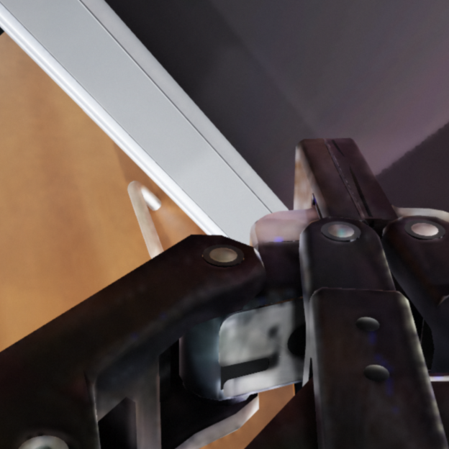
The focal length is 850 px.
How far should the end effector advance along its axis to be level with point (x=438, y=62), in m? Close to 0.201 m.
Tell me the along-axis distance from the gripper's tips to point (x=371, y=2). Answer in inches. 7.5 in more.
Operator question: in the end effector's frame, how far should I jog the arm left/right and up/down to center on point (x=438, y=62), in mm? You'd move 90 mm right and 38 mm down.
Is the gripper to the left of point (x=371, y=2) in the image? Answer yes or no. Yes.
